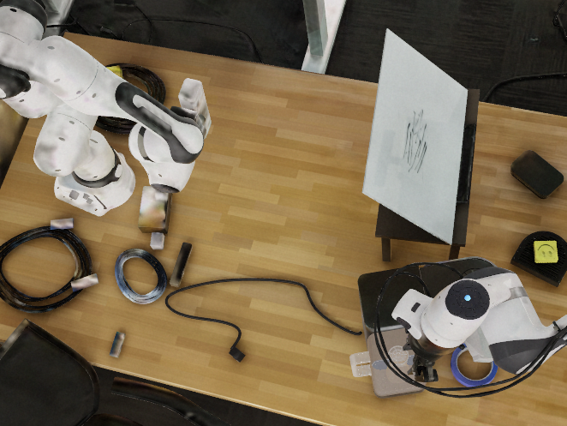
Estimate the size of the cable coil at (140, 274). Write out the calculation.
Physical size: about 12.1 cm
Edges: (120, 290), (159, 261)
Apparent size = sqrt((159 - 120)^2 + (290 - 261)^2) = 49 px
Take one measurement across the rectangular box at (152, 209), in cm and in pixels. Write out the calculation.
Physical size: about 7.7 cm
Edges: (140, 208), (170, 212)
Apparent size = sqrt((170 - 140)^2 + (212 - 208)^2) = 30 px
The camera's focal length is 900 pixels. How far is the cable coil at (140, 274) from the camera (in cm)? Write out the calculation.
Distance from the camera = focal length * physical size / apparent size = 900 * 12.1 / 49 = 222.2 cm
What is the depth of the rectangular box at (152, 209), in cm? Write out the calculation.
Distance from the camera = focal length * physical size / apparent size = 900 * 7.7 / 30 = 231.0 cm
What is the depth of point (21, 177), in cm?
246.8
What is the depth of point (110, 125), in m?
2.477
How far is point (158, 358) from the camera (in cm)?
220.0
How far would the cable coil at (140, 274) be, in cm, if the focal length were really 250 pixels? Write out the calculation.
Distance from the camera = focal length * physical size / apparent size = 250 * 12.1 / 49 = 61.7 cm
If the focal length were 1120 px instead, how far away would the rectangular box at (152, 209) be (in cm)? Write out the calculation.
Distance from the camera = focal length * physical size / apparent size = 1120 * 7.7 / 30 = 287.5 cm
